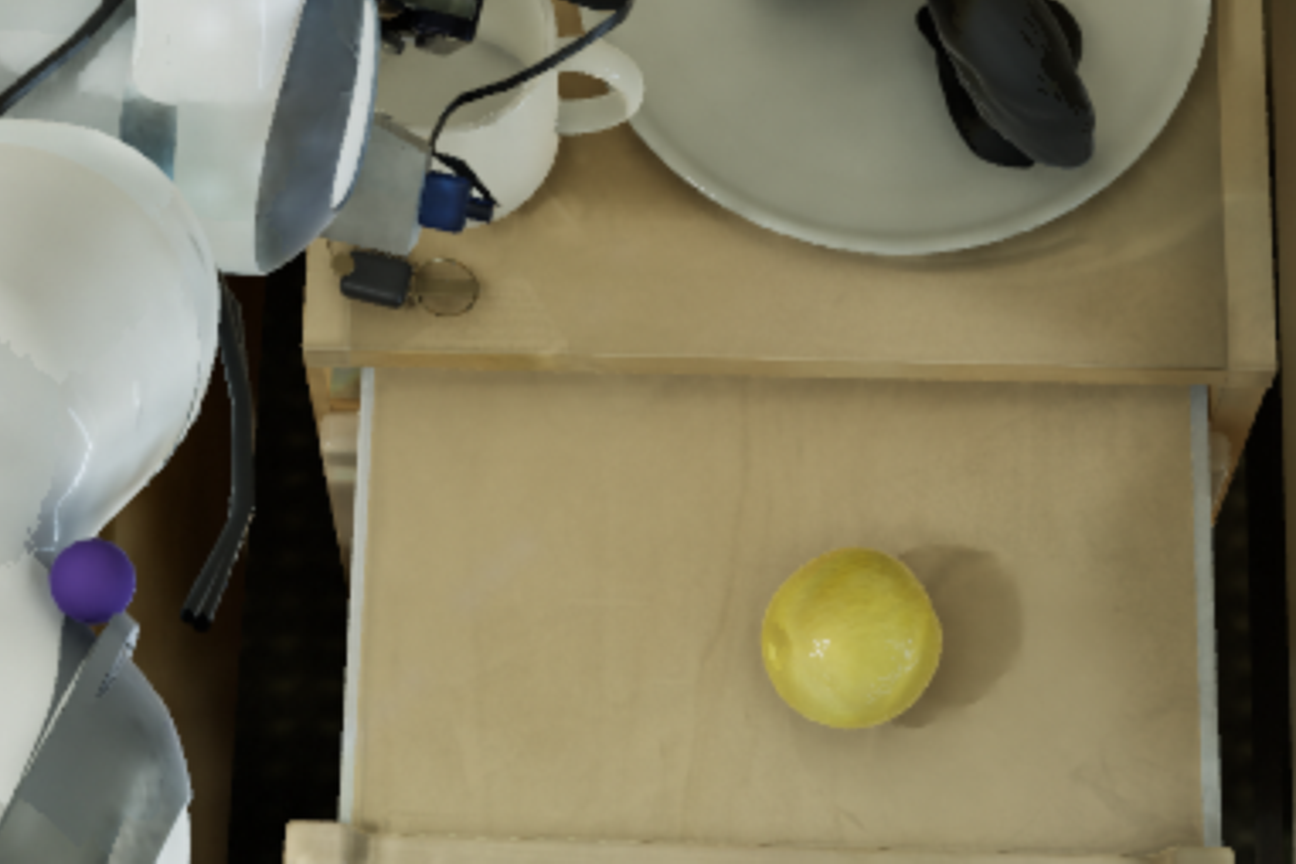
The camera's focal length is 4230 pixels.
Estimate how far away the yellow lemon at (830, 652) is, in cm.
166.8
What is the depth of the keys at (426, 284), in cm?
172.7
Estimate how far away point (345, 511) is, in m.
1.861
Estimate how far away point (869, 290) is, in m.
1.739
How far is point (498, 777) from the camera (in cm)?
170.1
